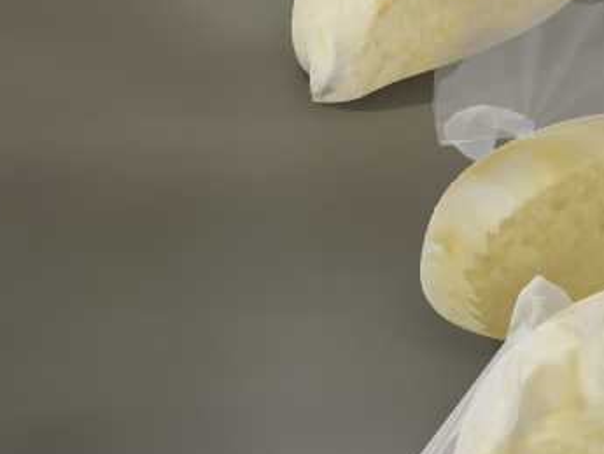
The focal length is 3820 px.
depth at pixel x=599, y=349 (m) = 1.12
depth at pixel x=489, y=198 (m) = 1.21
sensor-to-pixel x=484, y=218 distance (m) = 1.21
